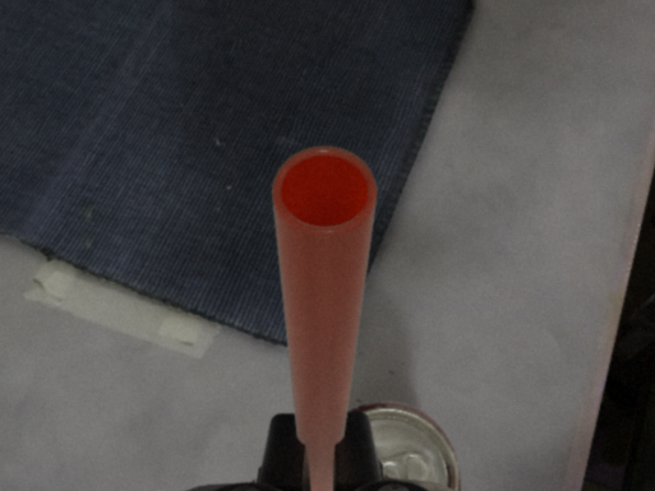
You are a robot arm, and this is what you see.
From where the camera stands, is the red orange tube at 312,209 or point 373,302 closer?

The red orange tube at 312,209.

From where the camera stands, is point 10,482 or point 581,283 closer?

Point 10,482.

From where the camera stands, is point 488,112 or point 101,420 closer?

Point 101,420.

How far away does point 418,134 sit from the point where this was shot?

49.9 centimetres.

